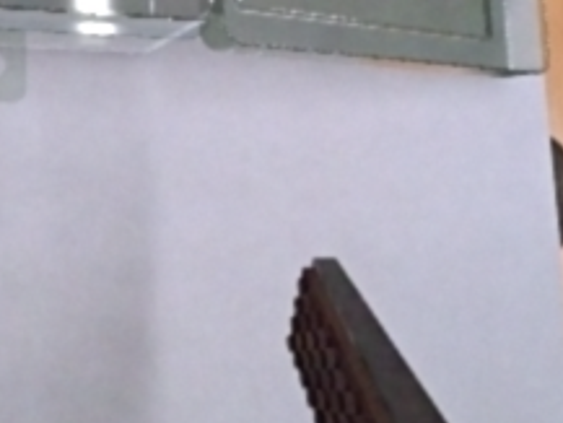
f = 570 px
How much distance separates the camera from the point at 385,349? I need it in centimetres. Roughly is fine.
It's 10 centimetres away.
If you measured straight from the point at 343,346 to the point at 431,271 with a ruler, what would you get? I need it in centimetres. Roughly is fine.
It comes to 13 centimetres.
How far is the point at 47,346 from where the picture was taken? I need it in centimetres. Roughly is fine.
Its depth is about 15 centimetres.
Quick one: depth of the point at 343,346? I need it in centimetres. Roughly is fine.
The camera is 10 centimetres from the point at 343,346.
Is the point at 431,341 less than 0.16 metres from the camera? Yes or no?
No.
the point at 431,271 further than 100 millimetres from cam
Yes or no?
Yes.
